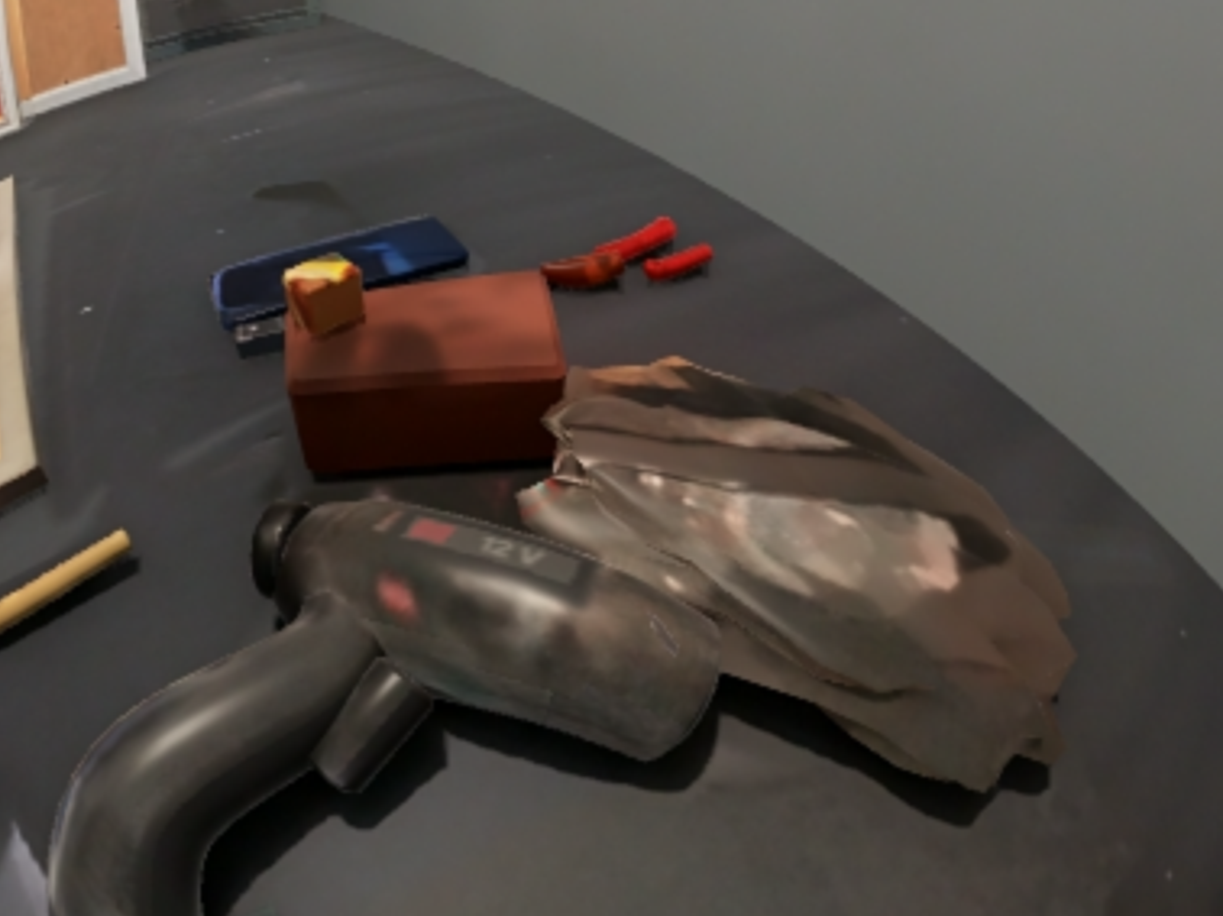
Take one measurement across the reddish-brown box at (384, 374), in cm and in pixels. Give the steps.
True size ≈ 11.0 cm
Opposite edges: (285, 381), (566, 362)
Apparent size = √((566 - 285)² + (381 - 362)²) = 282 px
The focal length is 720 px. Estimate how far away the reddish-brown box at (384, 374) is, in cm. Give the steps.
Depth = focal length × true size / apparent size = 720 × 11.0 / 282 = 28.1 cm
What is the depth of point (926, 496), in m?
0.27
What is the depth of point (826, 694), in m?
0.22
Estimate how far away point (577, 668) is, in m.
0.20
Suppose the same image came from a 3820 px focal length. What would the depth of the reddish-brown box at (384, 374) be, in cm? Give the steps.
Depth = focal length × true size / apparent size = 3820 × 11.0 / 282 = 149.0 cm
